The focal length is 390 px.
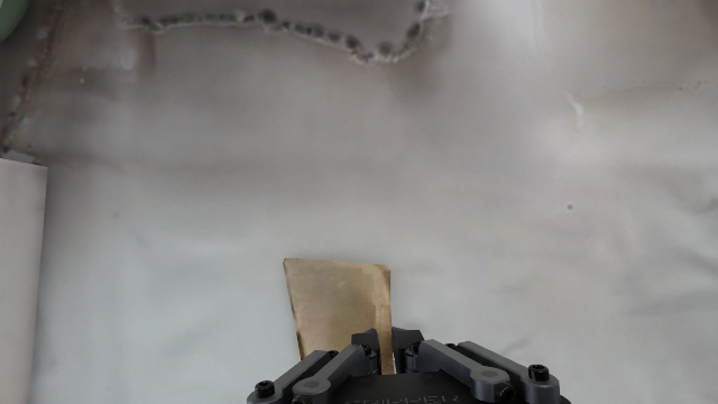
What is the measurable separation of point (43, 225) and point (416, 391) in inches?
10.70

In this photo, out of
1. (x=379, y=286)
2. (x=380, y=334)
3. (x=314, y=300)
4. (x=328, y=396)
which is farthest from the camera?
(x=314, y=300)

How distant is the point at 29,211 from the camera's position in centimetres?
25.0

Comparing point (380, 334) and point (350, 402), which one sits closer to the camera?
point (350, 402)

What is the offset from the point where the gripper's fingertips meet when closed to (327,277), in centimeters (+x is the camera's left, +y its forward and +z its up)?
(3.4, 2.3, 2.5)

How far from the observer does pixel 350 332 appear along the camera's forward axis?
0.786ft

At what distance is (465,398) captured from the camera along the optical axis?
113 millimetres

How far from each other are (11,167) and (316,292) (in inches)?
7.79

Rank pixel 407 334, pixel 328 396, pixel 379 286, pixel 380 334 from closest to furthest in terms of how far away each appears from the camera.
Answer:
1. pixel 328 396
2. pixel 407 334
3. pixel 380 334
4. pixel 379 286

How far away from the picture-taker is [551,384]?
0.346 feet

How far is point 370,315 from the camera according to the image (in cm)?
22.5

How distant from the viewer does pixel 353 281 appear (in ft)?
0.779

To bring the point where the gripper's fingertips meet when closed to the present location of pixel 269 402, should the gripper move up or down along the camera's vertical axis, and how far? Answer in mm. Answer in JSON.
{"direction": "up", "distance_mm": 19}

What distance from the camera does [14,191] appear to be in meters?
0.237

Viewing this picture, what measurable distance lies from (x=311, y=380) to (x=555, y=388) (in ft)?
0.224

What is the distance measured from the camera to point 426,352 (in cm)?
14.3

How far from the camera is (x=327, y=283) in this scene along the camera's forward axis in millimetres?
248

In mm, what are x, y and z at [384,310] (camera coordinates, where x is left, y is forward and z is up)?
(-14, 215, -60)

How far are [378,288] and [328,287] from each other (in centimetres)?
3.7

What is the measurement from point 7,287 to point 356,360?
232 millimetres

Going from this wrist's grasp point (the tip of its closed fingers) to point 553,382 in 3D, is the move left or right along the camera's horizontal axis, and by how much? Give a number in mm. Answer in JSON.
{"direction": "right", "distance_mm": 39}

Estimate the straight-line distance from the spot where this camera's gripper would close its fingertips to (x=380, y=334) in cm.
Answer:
1.8

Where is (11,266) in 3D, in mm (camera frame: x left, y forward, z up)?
(211, 239, -39)

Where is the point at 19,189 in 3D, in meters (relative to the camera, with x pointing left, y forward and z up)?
(0.209, 0.241, 0.008)

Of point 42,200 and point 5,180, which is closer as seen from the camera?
point 5,180

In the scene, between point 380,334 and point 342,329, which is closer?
point 380,334
